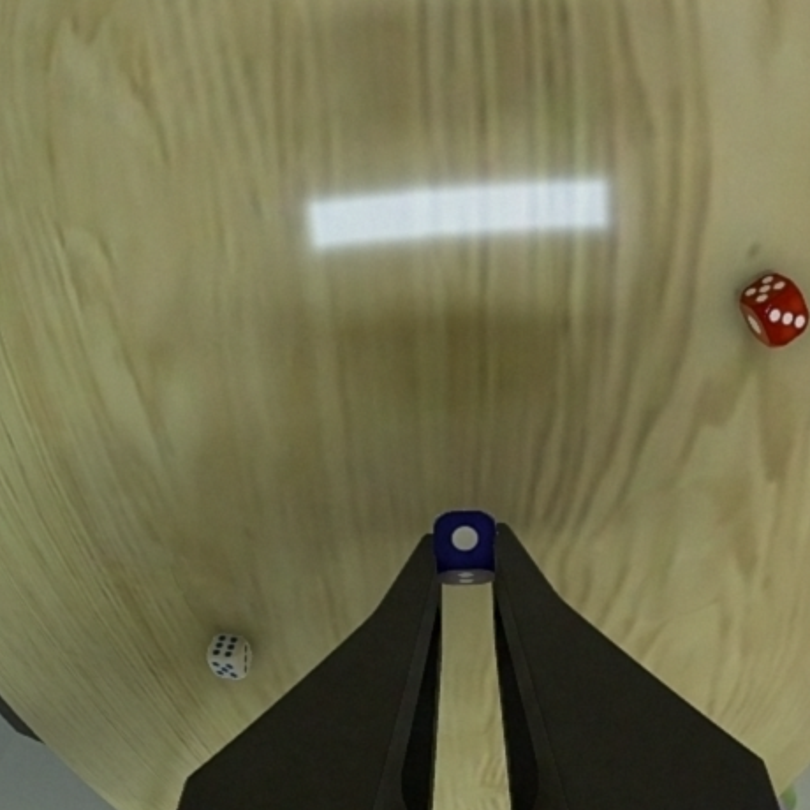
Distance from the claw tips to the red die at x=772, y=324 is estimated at four inches.
